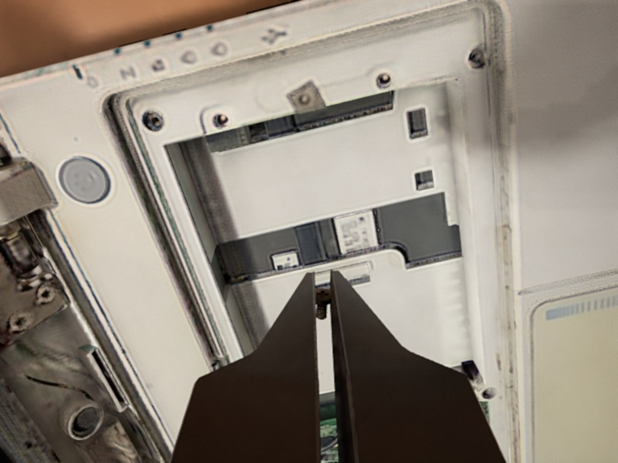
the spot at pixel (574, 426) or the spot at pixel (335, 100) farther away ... The spot at pixel (574, 426)
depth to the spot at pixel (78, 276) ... 121 mm
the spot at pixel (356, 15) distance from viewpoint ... 98 mm
